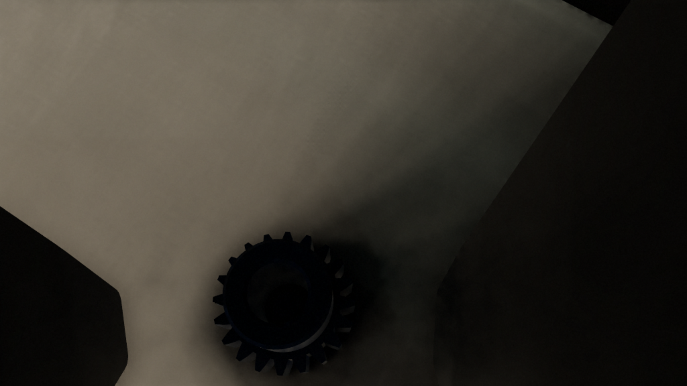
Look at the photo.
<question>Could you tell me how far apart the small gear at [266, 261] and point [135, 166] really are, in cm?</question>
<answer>Straight line: 4.1 cm.</answer>
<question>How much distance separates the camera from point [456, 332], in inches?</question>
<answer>Estimated at 2.7 in.</answer>
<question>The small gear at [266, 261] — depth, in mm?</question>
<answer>I'd say 83 mm.</answer>
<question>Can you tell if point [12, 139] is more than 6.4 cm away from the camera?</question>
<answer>yes</answer>
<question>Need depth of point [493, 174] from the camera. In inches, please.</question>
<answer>Point [493, 174] sits about 4.3 in away.</answer>
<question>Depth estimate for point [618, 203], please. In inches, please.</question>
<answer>1.2 in.</answer>
